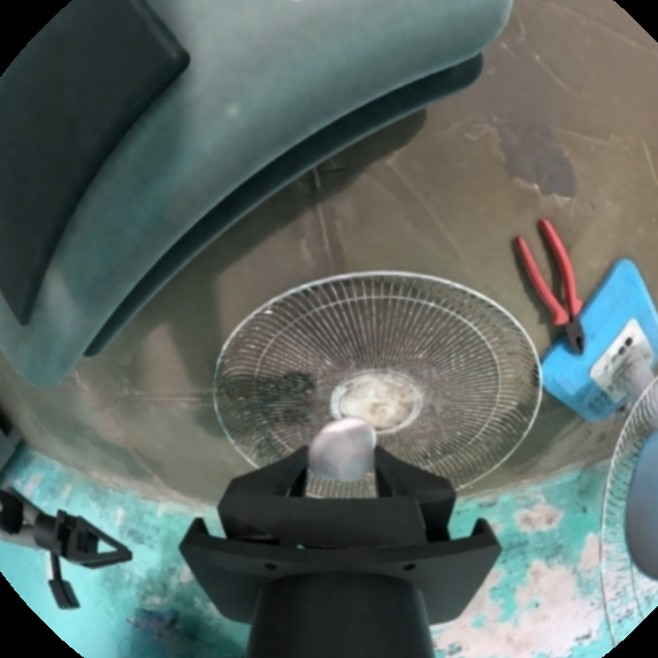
Is it the case that the point at [258, 553] lies farther from the camera than the fan blade cap nut at pixel [343, 441]? True or false?
False.

Is it the case that the red handled pliers at pixel [569, 323] lies farther from the camera than the point at [82, 395]? True or false?
False.

Is it the case that the point at [276, 474] lies farther from the camera than the point at [372, 327]? True or false?
False.

Is it the case that the point at [123, 303] lies farther from the camera than the point at [295, 465]? True or false?
True.

Could you tell me how far apart the red handled pliers at pixel [569, 323] and the fan blade cap nut at pixel [343, 441] really are in inches? Leave out the unit.
12.2

Could you tell me how far apart the point at [276, 474] and the point at [556, 473] really are in inches? Leave out the unit.
29.0

